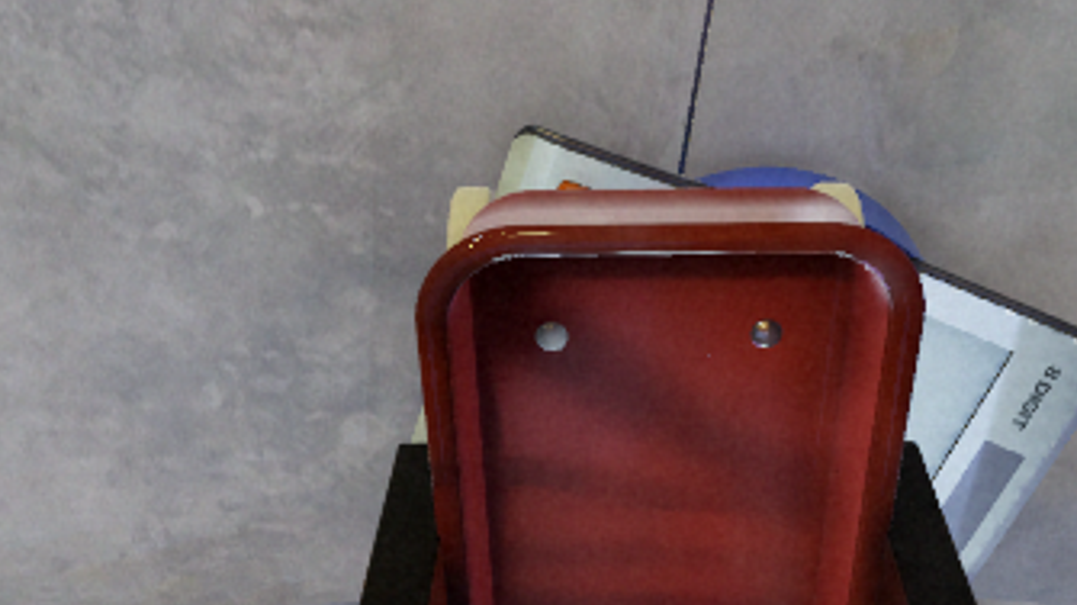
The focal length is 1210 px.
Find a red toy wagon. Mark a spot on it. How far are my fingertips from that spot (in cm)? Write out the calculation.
Where the fingertips would meet: at (655, 488), depth: about 15.7 cm
Red toy wagon: at (679, 471), depth: about 14.9 cm
Ahead = object depth - fingertip depth = 14.9 - 15.7 = -0.8 cm
Right of the fingertips: about 0.3 cm
Down from the fingertips: about -0.3 cm
Distance = sqrt(ahead^2 + right^2 + down^2) = sqrt((-0.8)^2 + 0.3^2 + (-0.3)^2) = 0.9 cm
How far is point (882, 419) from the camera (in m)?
0.13
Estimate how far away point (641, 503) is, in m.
0.15
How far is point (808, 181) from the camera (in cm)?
29.0
